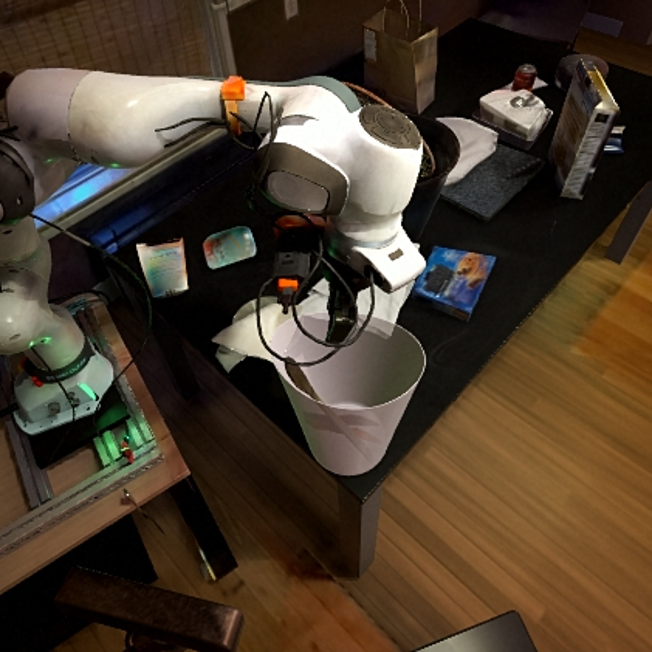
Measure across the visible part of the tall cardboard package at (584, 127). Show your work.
Real span ≈ 31.5 cm
Edges: (563, 196), (601, 77)
Apparent span = √((601 − 563)² + (196 − 77)²) = 125 px
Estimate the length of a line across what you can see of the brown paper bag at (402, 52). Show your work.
Real span ≈ 22.7 cm
Edges: (363, 52), (436, 52)
Apparent span = 436 − 363 = 73 px
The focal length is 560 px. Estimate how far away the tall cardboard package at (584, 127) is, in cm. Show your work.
Depth = focal length × real span ÷ apparent span = 560 × 31.5 ÷ 125 = 141.1 cm
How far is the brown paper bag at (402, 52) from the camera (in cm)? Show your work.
Depth = focal length × real span ÷ apparent span = 560 × 22.7 ÷ 73 = 174.1 cm
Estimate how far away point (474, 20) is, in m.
2.237
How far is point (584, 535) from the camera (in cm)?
169.5
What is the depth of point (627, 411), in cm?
193.4
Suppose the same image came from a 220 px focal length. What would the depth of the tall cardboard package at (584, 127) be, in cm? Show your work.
Depth = focal length × real span ÷ apparent span = 220 × 31.5 ÷ 125 = 55.4 cm
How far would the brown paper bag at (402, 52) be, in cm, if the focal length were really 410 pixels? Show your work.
Depth = focal length × real span ÷ apparent span = 410 × 22.7 ÷ 73 = 127.5 cm
